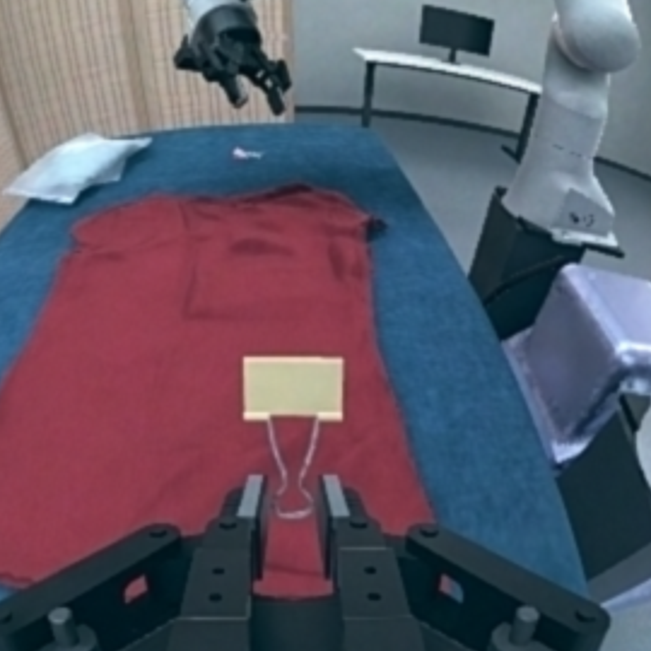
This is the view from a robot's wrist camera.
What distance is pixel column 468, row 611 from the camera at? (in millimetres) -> 80
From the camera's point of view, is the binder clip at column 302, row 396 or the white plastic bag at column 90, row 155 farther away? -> white plastic bag
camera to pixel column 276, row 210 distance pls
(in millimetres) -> 572
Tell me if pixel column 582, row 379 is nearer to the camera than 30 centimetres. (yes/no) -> No.
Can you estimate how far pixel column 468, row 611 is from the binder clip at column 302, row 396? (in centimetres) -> 8.3
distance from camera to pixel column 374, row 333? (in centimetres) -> 41.1
